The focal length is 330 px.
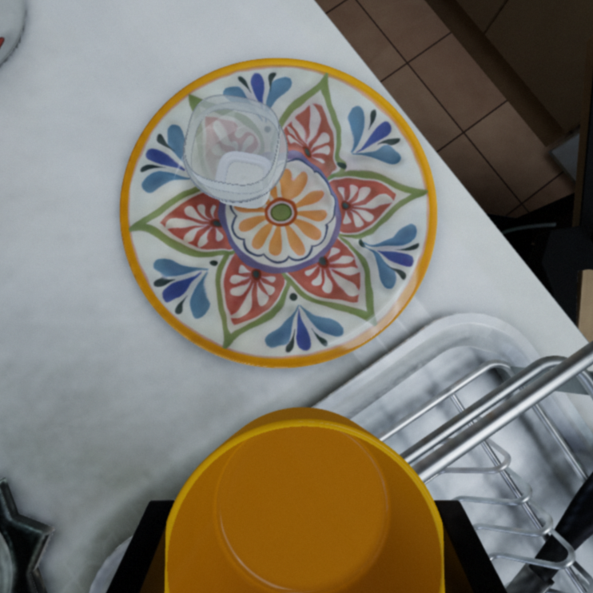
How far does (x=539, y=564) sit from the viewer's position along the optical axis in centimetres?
22.0

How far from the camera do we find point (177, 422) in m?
0.274

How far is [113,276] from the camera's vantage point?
0.283m

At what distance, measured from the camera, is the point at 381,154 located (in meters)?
0.286

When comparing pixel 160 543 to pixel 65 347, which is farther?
pixel 65 347

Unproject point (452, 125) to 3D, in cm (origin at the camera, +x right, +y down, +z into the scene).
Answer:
(59.7, -65.0, 127.2)

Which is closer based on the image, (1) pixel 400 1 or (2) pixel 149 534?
(2) pixel 149 534

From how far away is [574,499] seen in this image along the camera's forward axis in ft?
0.800

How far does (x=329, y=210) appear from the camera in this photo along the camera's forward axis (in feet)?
0.948

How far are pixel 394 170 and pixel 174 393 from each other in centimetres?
26.4

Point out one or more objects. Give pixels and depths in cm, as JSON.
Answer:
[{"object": "clear plastic container", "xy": [216, 160], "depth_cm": 28.1}, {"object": "silver dish rack", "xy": [530, 394], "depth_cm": 15.5}, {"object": "black star-shaped slab", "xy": [2, 507], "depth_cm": 25.6}]

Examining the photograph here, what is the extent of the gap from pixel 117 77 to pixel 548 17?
1.323m

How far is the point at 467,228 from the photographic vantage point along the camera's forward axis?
29.7 centimetres

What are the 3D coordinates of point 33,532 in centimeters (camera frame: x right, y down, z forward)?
(-20.1, 18.1, 25.5)

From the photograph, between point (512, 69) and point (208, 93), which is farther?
point (512, 69)

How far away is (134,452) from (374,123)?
34.1cm

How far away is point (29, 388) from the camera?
0.272 m

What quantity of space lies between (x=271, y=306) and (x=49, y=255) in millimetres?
194
